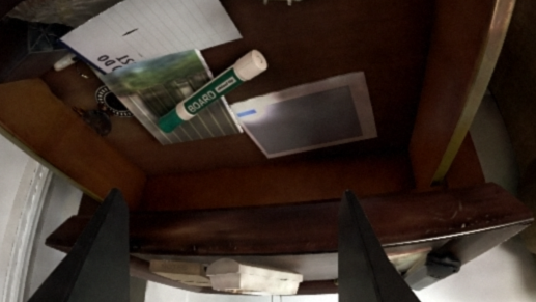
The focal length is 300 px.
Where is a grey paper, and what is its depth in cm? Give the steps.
Location: (342, 115)
Edge pixels: (246, 131), (370, 103)
Size in the image = √((370 − 246)² + (131 − 103)²) = 127 px
Real size ≈ 12.7 cm
Depth = focal length × real size / size in the image = 300 × 12.7 / 127 = 30.0 cm
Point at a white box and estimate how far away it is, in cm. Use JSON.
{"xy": [244, 276], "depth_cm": 33.9}
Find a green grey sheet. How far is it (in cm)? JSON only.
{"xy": [164, 77], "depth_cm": 23.6}
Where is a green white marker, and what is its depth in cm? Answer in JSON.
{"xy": [225, 81], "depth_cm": 22.4}
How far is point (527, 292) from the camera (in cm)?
44.3
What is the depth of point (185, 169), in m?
0.393
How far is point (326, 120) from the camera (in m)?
0.286
